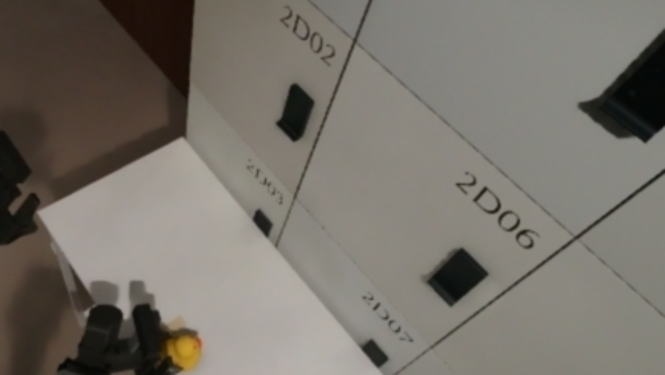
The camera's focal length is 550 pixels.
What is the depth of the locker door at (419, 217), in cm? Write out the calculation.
True span ≈ 37.6 cm
Edges: (322, 130), (503, 291)
Span in the image = √((503 - 322)² + (291 - 130)²) = 242 px
Distance = focal length · true span / span in the image = 550 · 37.6 / 242 = 85.5 cm
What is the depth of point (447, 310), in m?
0.915
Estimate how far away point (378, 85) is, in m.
0.800
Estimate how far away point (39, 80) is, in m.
2.436
